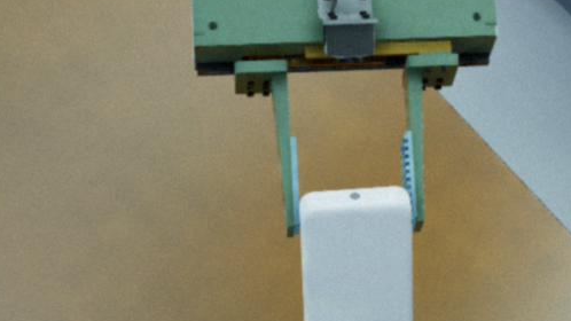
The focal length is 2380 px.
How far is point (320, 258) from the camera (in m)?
1.19
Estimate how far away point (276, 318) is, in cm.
152.3
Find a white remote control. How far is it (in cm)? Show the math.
Position in the image: (342, 261)
Edge pixels: (304, 298), (412, 294)
Size in pixels = √((412 - 304)² + (298 - 294)²) = 108 px
Actual size ≈ 5.5 cm
Distance = focal length · actual size / size in pixels = 2380 · 5.5 / 108 = 121.2 cm
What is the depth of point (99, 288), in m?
1.54
